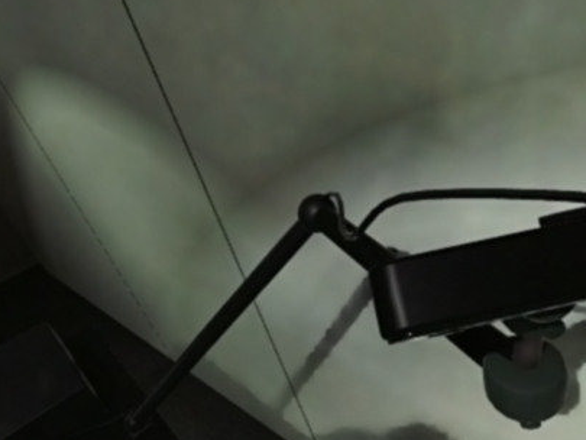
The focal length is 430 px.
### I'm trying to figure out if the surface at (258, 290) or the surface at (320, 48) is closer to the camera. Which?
The surface at (258, 290).

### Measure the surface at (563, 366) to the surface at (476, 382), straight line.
Around 24.6 in, point to point.

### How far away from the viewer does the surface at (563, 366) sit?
I'd say 8.7 in.

